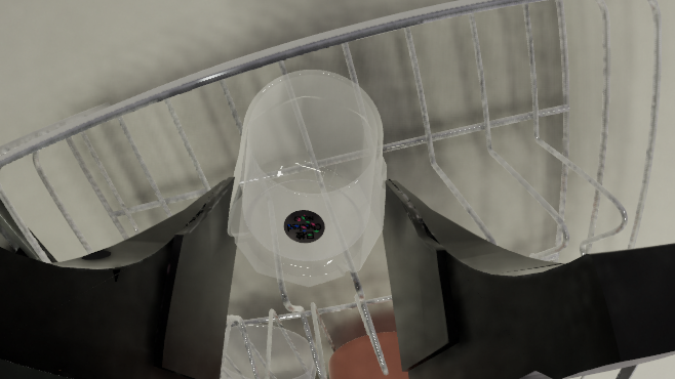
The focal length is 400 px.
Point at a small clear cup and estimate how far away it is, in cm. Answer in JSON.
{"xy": [313, 132], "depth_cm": 12.3}
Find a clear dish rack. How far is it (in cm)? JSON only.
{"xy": [55, 131], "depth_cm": 10.1}
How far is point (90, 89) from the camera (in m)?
0.212
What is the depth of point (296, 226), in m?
0.123
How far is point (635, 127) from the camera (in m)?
0.204
